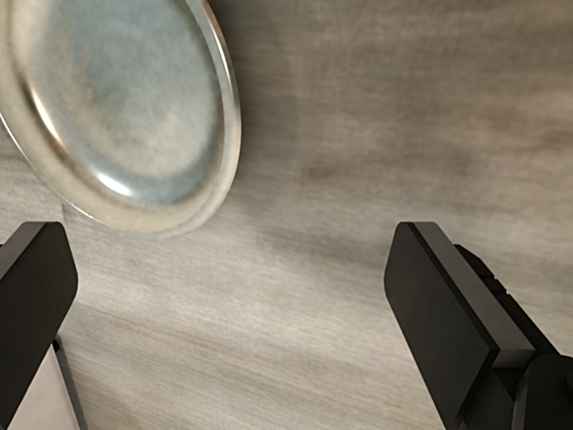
Input: Current distance from fingertips to point column 361, row 373 in inches? Roughly is fine.
Output: 8
Input: Approach-axis distance from fingertips to point column 283, row 171, please. Measure in inches. Roughly is fine.
Output: 4
Input: Say whether point column 259, row 7 is less than 2in from the pincer tips. Yes or no?
Output: no
Input: Does the extended centerline of the gripper come within 0.74in of point column 283, row 171? Yes or no?
Output: no
